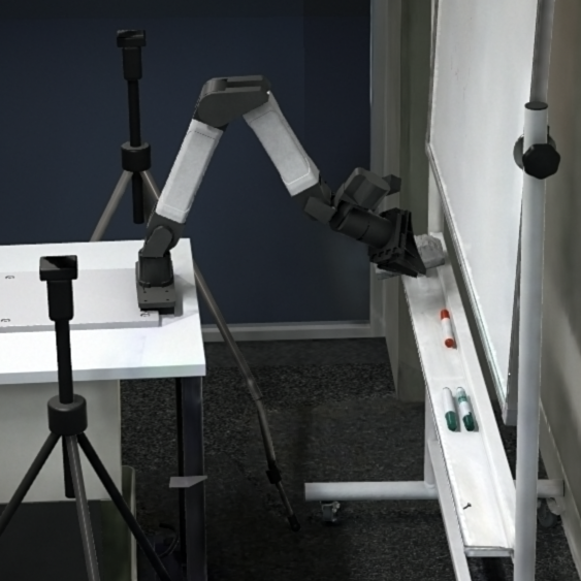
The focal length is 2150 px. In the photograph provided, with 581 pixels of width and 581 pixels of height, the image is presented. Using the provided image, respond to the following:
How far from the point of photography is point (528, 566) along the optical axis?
3.18 m

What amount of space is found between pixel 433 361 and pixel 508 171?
28.55 inches

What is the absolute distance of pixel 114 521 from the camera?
4.26 m

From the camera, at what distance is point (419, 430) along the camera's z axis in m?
5.03

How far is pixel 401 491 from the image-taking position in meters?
4.57

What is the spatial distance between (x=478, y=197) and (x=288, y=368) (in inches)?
74.74

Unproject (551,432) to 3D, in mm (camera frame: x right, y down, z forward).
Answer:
(580, 316, 4771)

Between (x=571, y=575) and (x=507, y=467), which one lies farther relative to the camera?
(x=571, y=575)

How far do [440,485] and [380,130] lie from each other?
48.15 inches

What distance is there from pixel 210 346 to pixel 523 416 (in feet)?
8.03

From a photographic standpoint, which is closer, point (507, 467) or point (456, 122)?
point (507, 467)

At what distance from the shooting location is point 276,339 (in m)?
5.49

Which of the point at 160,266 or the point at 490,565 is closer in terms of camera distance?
the point at 160,266

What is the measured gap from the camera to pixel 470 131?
3.61 meters

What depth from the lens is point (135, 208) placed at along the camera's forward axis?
180.31 inches

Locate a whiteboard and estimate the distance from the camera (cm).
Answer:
(497, 220), 327.7 cm

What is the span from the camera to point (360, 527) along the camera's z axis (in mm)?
4615

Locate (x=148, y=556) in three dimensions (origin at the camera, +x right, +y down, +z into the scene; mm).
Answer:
(-250, 467, 3758)
